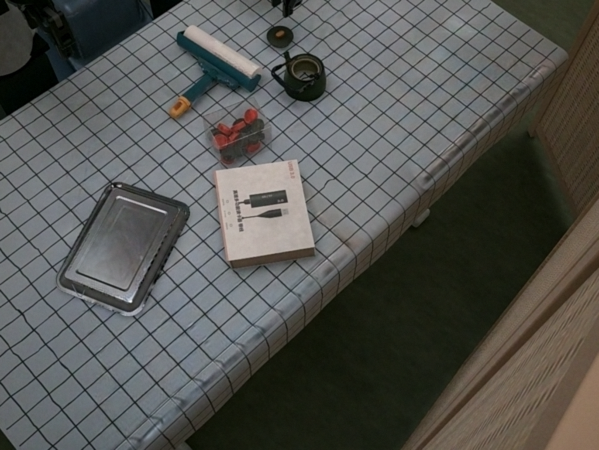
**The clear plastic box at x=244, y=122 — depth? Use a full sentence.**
The distance from the camera to the clear plastic box at x=244, y=122 is 1.37 meters.

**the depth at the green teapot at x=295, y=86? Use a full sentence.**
In this image, the depth of the green teapot at x=295, y=86 is roughly 1.46 meters.

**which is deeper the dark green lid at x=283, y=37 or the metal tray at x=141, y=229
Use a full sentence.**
Checking the dark green lid at x=283, y=37 against the metal tray at x=141, y=229, the farther from the camera turns out to be the dark green lid.

